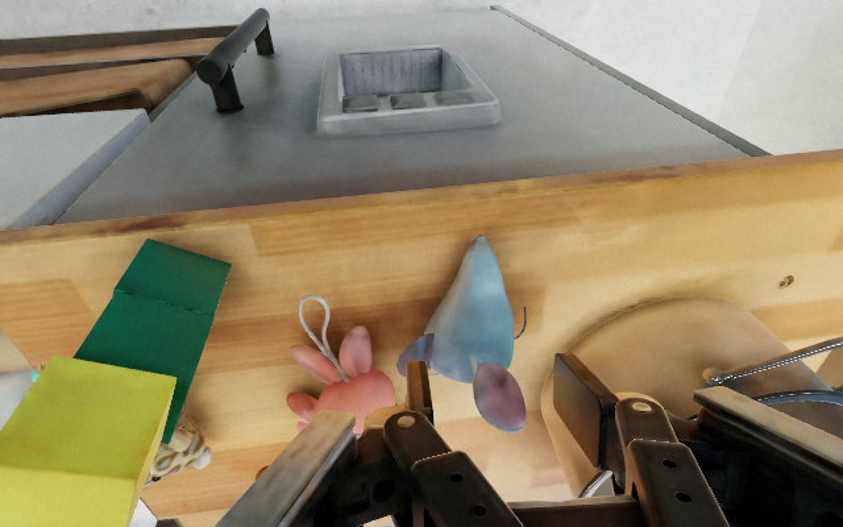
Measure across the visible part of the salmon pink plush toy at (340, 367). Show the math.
Actual size ~ 4.6 cm
Edges: (289, 350), (393, 386)
Size in pixels = sqrt((393 - 289)**2 + (386 - 350)**2) = 110 px
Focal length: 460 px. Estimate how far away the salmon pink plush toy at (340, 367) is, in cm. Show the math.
Distance from the camera = focal length * actual size / size in pixels = 460 * 4.6 / 110 = 19.2 cm
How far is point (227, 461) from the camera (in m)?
0.249
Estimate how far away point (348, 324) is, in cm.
20.0
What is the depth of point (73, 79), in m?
0.415
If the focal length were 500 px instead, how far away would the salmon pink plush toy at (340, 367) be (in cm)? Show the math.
Distance from the camera = focal length * actual size / size in pixels = 500 * 4.6 / 110 = 20.9 cm
